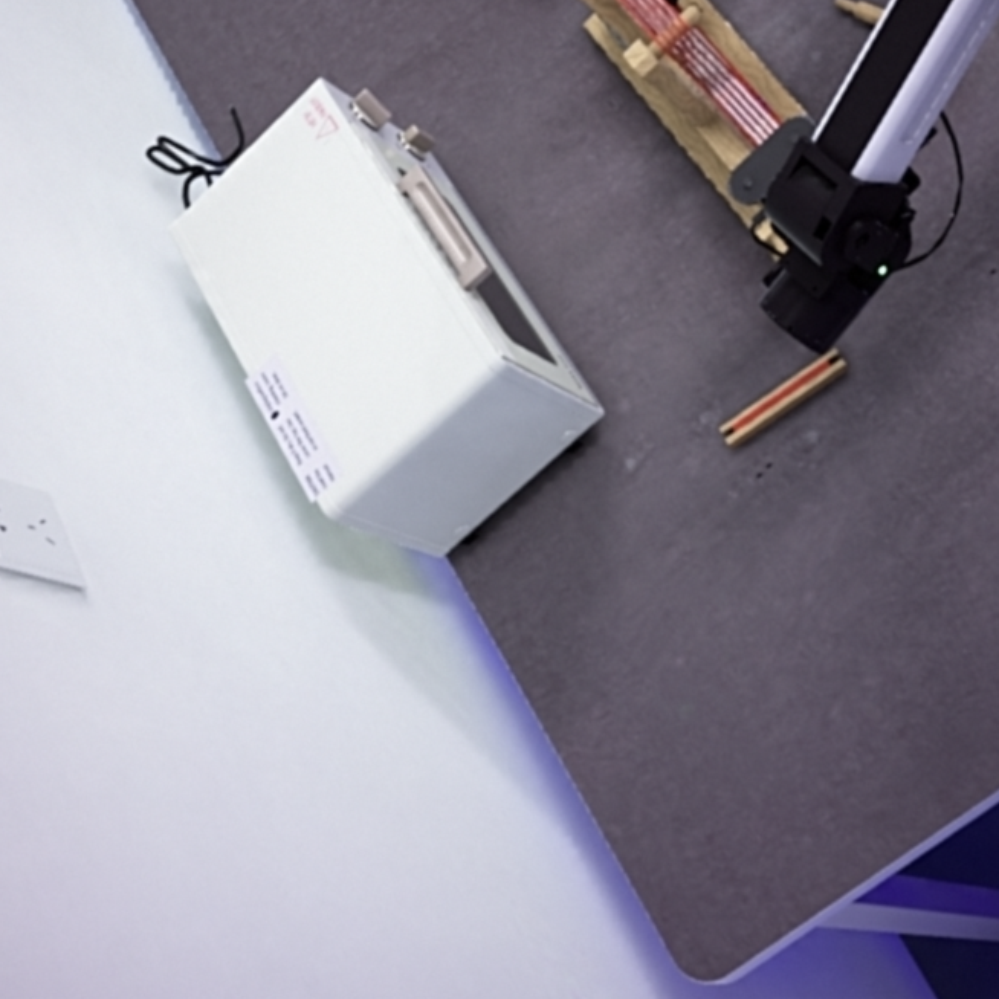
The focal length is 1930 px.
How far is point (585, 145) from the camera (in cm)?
178.6
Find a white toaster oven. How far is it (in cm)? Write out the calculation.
Location: (388, 413)
Edges: (259, 139), (492, 511)
Size in pixels = √((492 − 259)² + (511 − 139)²) = 439 px
Actual size ≈ 39.0 cm
Distance = focal length × actual size ÷ size in pixels = 1930 × 39.0 ÷ 439 = 171.5 cm
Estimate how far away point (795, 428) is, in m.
1.604
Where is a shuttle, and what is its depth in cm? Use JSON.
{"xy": [770, 414], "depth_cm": 161.2}
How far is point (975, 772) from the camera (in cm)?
145.5
